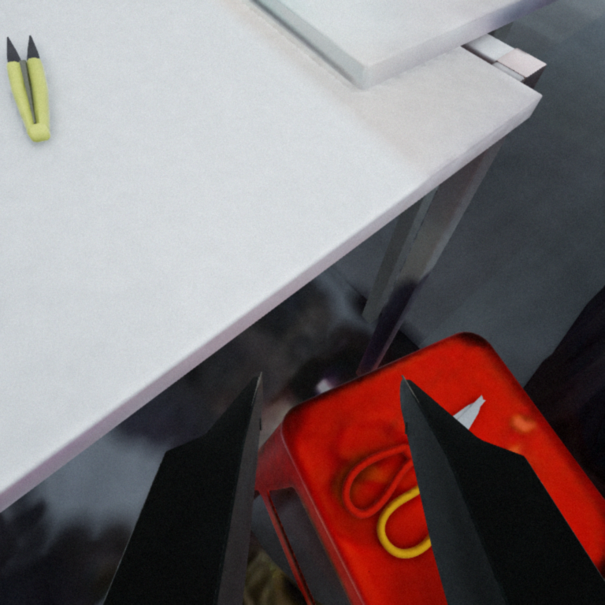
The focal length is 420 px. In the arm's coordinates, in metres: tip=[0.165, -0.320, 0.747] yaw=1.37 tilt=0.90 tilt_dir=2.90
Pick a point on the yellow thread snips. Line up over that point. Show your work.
Yellow thread snips: at (24, 93)
Spot straight below the gripper: (284, 516)
Offset right in the picture ~ -0.167 m
Offset up in the picture ~ 0.196 m
Picture right, in the arm's axes = (cos(yaw), sin(yaw)) = (cos(1.37), sin(1.37)) = (0.199, 0.980)
Picture up, in the arm's axes = (-sin(yaw), cos(yaw)) = (-0.980, 0.199)
Move = offset right * picture right + offset up * picture up = -0.167 * (0.199, 0.980) + 0.196 * (-0.980, 0.199) = (-0.225, -0.125) m
Target = tip + move = (0.165, -0.320) + (-0.225, -0.125) = (-0.060, -0.445) m
Length of the move = sqrt((-0.225)**2 + (-0.125)**2) = 0.257 m
Lined up already (within 0.02 m)? 0.257 >= 0.02, so no
